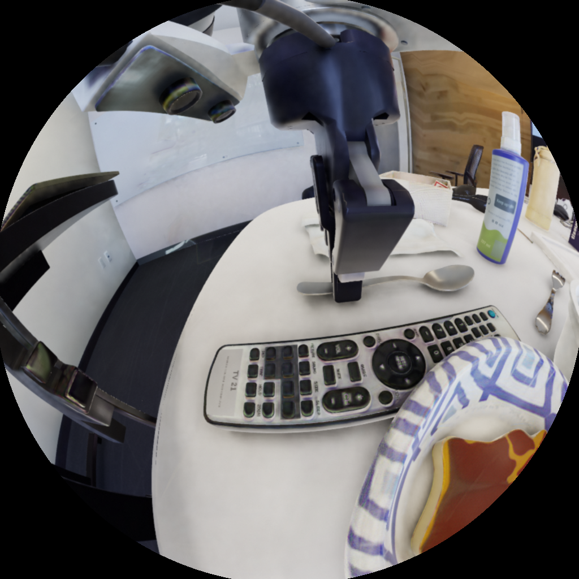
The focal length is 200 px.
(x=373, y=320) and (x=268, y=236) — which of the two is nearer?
(x=373, y=320)

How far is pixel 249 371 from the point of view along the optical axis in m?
0.096

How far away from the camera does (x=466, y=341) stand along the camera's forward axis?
0.280ft

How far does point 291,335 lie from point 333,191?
0.100 m

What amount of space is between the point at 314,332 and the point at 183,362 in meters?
0.102

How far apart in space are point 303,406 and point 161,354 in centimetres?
131.8

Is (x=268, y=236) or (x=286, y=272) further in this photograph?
(x=268, y=236)

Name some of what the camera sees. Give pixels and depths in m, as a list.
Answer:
- spoon (444, 279): 0.156 m
- spray bottle (494, 227): 0.144 m
- chair (474, 155): 0.904 m

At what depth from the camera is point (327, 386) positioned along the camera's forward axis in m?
0.086

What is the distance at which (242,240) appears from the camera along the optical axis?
0.955ft

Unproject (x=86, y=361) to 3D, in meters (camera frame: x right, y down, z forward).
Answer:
(-1.663, 0.587, 0.997)

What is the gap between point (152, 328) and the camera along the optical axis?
4.109 feet

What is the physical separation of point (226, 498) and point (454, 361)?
12.8 cm

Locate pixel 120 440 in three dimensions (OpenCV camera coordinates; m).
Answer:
(-0.154, 0.138, 0.102)

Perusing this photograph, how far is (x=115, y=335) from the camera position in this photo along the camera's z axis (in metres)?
1.243

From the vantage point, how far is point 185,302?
1442 millimetres

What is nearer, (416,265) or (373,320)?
(373,320)

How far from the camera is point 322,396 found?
8.3cm
